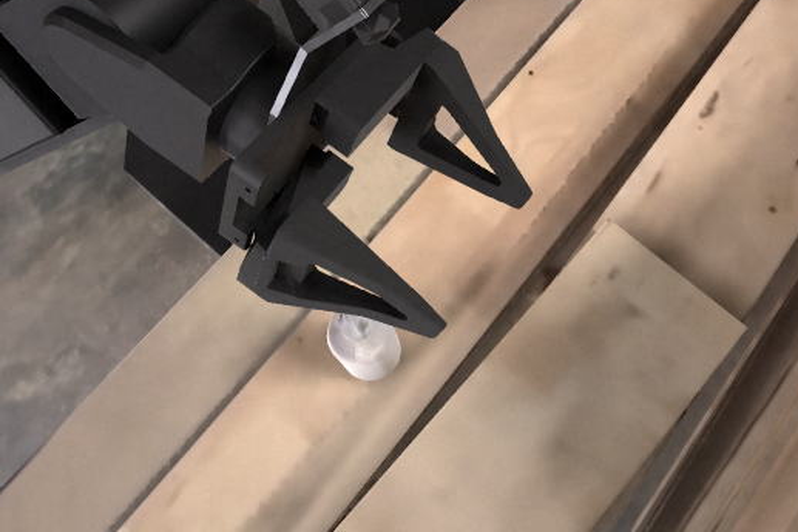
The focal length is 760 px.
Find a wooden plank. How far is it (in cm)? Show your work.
Location: (588, 370)
Endpoints: (473, 370), (617, 496)
Size in pixels = sqrt((617 - 473)^2 + (496 - 370)^2) = 191 px
True size ≈ 10.1 cm
Depth = focal length * true size / size in pixels = 760 * 10.1 / 191 = 40.2 cm
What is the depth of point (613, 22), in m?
0.61
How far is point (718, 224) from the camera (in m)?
0.48
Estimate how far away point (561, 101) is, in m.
0.58
